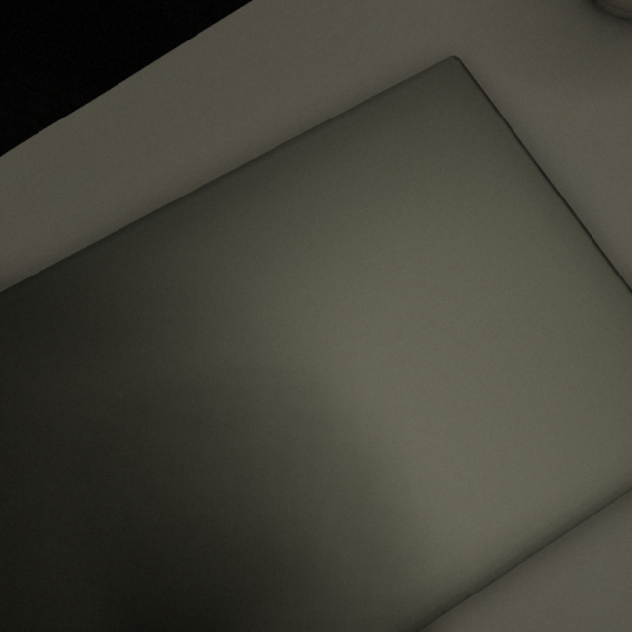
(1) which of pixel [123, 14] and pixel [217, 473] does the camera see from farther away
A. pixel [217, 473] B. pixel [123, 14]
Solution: B.
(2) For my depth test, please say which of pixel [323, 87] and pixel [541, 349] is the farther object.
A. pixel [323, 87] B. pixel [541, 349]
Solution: A.
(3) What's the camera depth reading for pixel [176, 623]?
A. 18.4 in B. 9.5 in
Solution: B.
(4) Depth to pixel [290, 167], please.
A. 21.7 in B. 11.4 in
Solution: B.
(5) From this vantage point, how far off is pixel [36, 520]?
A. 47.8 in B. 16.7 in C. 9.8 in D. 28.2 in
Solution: C.
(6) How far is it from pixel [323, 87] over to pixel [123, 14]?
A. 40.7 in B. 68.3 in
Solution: A.
